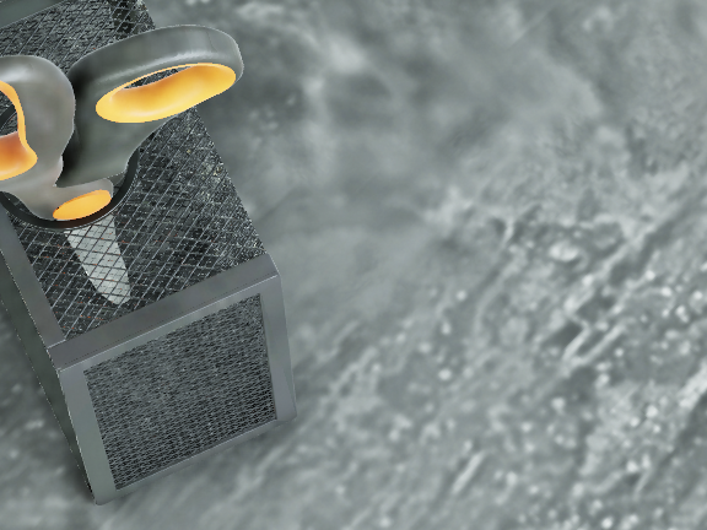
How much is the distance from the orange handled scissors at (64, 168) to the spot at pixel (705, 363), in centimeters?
approx. 21.3 centimetres
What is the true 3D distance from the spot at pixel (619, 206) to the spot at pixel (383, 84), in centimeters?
approx. 7.5 centimetres
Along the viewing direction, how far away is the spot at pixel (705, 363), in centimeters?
approx. 102.4 centimetres
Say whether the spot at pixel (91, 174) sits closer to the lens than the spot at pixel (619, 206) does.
yes
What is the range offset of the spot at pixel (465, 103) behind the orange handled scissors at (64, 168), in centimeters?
approx. 15.5 centimetres
